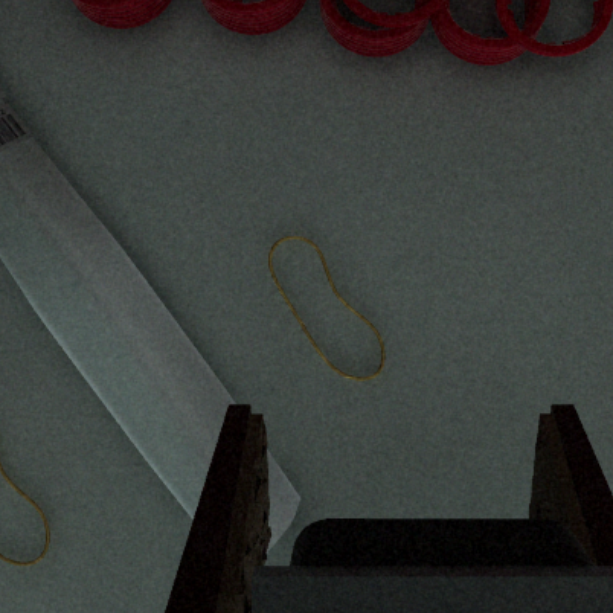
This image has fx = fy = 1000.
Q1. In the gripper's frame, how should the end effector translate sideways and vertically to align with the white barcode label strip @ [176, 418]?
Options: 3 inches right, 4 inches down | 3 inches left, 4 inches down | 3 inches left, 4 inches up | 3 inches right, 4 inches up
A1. 3 inches left, 4 inches down

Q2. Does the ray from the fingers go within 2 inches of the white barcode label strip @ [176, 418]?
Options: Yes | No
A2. No

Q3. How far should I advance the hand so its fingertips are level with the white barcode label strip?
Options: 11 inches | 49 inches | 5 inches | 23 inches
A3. 5 inches

